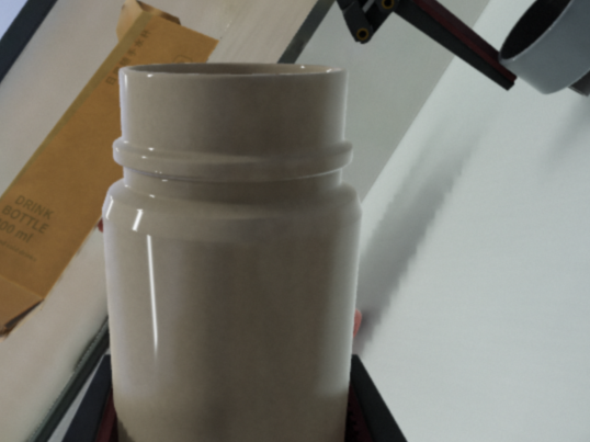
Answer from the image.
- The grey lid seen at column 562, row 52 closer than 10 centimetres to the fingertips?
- No
